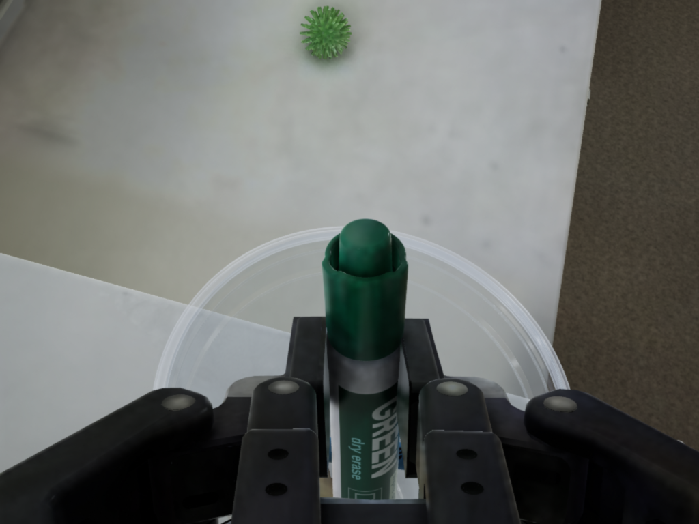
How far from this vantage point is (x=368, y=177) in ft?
1.995

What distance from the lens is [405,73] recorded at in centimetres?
66.0

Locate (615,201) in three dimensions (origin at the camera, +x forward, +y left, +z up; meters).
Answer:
(1.697, -0.537, 0.122)

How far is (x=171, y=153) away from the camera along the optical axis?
0.600m

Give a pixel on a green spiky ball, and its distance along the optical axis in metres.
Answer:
[332,37], 0.635 metres

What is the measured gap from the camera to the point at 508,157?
0.630 m

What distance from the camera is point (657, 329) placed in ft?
5.135

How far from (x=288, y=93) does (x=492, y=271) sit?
8.14 inches

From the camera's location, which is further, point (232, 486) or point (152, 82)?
point (152, 82)

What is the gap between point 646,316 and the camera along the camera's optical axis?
5.169 feet

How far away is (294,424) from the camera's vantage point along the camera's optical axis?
0.140m

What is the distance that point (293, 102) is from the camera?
2.080 feet

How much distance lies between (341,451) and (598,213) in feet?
5.120

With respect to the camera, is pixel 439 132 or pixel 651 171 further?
pixel 651 171

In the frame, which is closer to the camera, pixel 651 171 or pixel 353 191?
pixel 353 191

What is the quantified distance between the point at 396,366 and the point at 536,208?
0.448 metres

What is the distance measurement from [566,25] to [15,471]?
26.13 inches

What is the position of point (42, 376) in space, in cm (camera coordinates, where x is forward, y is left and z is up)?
(29.4, 10.8, -4.0)
